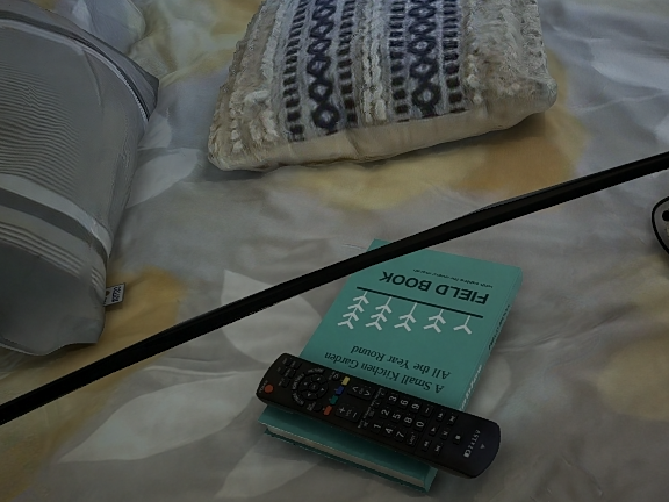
- The black remote seen at (400, 413) vs the grey striped pillow seen at (4, 243): is the first one nearer the camera? True or false?
- True
- depth check: the spot at (129, 7) vs the spot at (397, 397), which is farther
- The spot at (129, 7)
- Looking at this photo, what's the depth of the spot at (536, 264), in inches?
- Approx. 31 inches
- Say how much deeper the spot at (349, 110) sits than the spot at (537, 496). [inches]
- Approx. 16 inches
- So how far away from us is the spot at (633, 34) in this picture, in inches?
- Approx. 42 inches
- Depth estimate for the spot at (423, 330), please. [inches]
- Approx. 27 inches
